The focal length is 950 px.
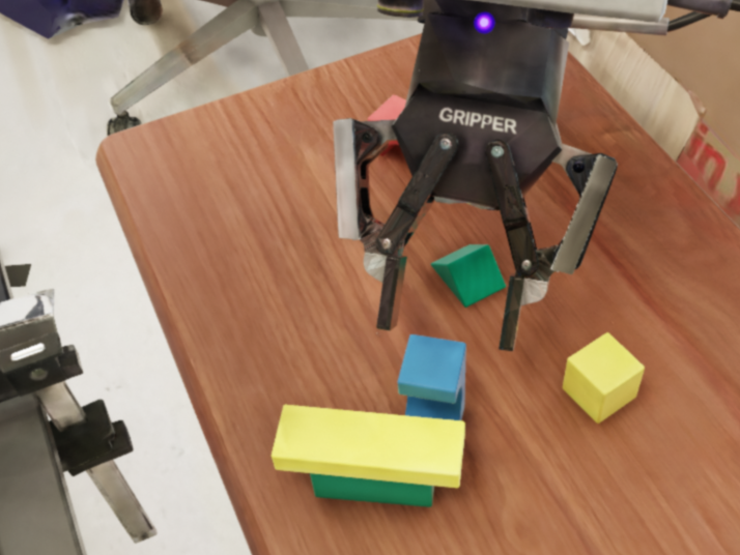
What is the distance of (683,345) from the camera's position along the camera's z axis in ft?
1.73

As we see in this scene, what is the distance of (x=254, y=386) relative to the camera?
53.0 centimetres

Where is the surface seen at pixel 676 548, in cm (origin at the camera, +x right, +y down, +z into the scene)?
(14.9, 13.2, 45.4)

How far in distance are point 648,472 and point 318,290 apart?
0.708 ft

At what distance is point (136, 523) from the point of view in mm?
700

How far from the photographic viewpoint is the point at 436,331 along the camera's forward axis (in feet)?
1.79

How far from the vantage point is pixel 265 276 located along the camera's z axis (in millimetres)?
579

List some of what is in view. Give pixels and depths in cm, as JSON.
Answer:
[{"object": "green block", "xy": [476, 267], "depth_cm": 55.3}, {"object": "blue arch block", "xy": [428, 390], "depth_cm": 45.3}, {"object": "yellow long block", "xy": [413, 444], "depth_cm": 45.0}]

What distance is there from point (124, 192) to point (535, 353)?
29.1 cm

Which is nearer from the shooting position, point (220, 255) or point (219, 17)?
point (220, 255)

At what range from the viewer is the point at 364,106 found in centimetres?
67.1

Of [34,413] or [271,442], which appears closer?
[271,442]

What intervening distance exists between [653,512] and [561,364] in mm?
96

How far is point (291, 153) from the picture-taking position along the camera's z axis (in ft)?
2.12

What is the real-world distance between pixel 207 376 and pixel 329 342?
2.76 inches

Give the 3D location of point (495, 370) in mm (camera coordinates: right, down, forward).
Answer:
(70, 52, 525)

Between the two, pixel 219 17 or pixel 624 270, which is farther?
pixel 219 17

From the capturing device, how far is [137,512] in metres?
0.69
